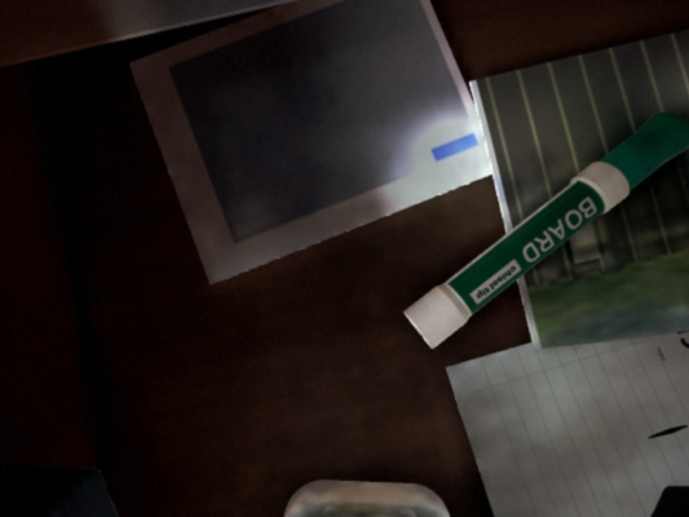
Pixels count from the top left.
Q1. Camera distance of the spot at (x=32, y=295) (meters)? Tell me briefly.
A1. From the lens, the spot at (x=32, y=295) is about 0.144 meters away.

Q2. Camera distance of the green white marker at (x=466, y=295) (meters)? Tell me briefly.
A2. From the lens, the green white marker at (x=466, y=295) is about 0.139 meters away.

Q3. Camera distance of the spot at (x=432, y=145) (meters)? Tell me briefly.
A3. From the lens, the spot at (x=432, y=145) is about 0.160 meters away.

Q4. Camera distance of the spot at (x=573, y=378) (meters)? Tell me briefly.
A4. From the lens, the spot at (x=573, y=378) is about 0.146 meters away.

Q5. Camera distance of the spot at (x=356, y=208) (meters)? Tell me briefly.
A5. From the lens, the spot at (x=356, y=208) is about 0.160 meters away.

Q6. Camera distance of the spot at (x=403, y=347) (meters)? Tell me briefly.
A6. From the lens, the spot at (x=403, y=347) is about 0.158 meters away.

